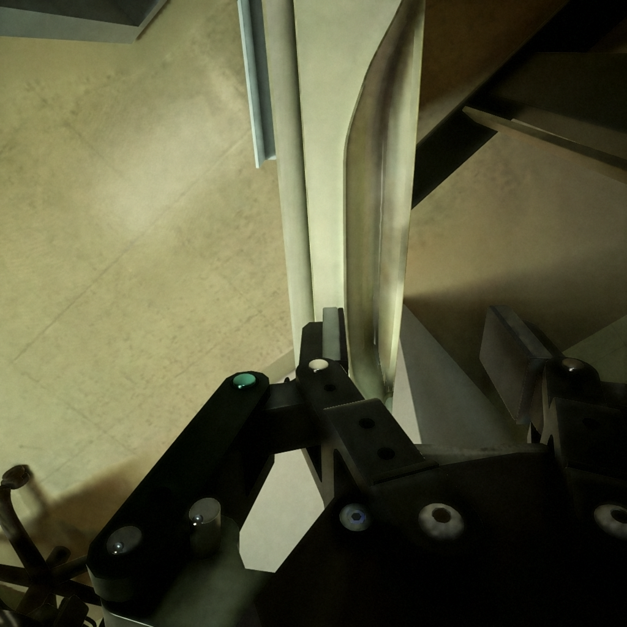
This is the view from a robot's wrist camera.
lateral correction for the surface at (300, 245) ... left
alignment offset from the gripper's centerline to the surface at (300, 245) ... left 1.6 inches, then up 0.9 inches
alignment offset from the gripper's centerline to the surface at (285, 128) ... left 1.7 inches, then up 2.5 inches
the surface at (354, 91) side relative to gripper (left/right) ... left
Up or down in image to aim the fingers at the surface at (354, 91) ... up
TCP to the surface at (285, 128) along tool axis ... 0.7 inches
